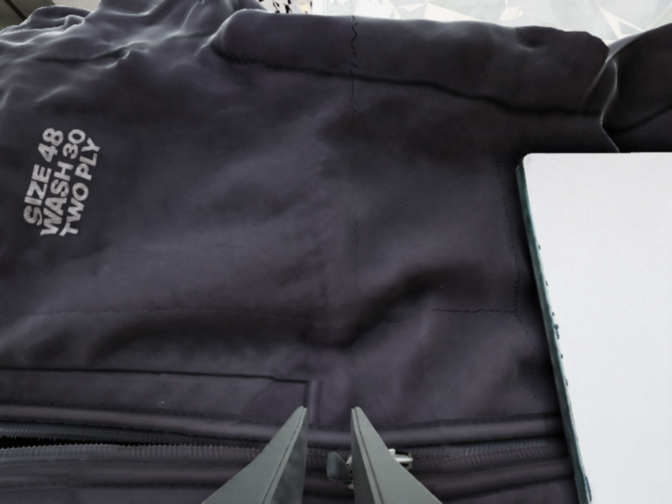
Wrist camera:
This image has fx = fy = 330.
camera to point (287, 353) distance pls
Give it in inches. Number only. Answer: 5.5
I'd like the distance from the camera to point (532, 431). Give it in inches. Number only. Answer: 5.3
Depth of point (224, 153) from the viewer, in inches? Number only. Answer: 6.5
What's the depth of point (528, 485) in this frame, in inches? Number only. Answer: 5.0
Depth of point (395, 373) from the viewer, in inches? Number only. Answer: 5.2
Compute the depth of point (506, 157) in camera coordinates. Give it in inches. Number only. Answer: 6.9
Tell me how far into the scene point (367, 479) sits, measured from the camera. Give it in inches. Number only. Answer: 2.5
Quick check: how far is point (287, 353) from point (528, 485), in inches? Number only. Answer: 4.2
